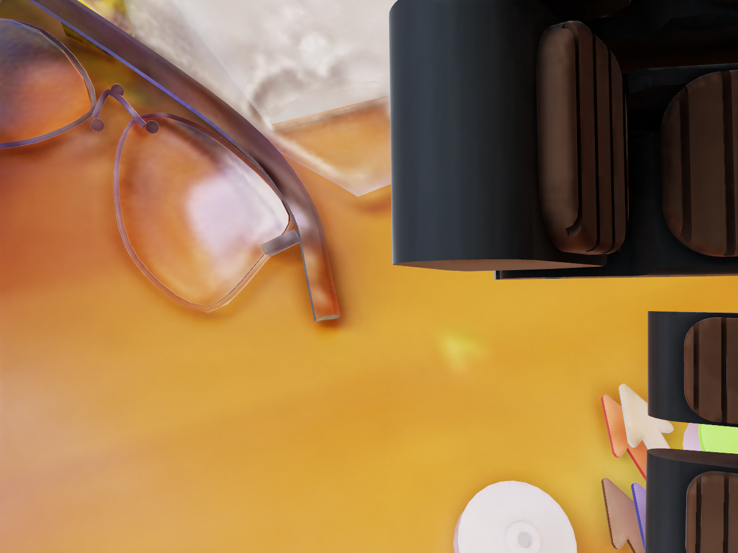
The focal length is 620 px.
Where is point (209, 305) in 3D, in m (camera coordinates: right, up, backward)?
(-0.040, -0.007, -0.155)

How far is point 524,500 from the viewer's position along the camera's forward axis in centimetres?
13.0

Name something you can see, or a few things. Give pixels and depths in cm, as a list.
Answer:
- clear eyeglasses (173, 180): 17.0 cm
- white sheet (295, 112): 19.0 cm

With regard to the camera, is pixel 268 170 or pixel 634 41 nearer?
pixel 634 41

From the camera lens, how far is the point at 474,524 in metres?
0.128

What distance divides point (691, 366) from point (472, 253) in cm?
8.2

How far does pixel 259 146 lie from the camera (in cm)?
15.6

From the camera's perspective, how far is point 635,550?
0.137m

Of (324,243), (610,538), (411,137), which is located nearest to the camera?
(411,137)

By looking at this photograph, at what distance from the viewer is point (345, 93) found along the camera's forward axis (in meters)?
0.195

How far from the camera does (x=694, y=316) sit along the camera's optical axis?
109 millimetres

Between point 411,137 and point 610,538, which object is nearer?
point 411,137

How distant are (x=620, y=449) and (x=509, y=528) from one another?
0.039 meters

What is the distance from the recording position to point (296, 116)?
189 millimetres

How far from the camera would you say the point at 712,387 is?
0.105m

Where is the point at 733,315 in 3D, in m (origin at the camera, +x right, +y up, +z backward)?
(0.062, -0.007, -0.106)

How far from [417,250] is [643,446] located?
0.420 ft
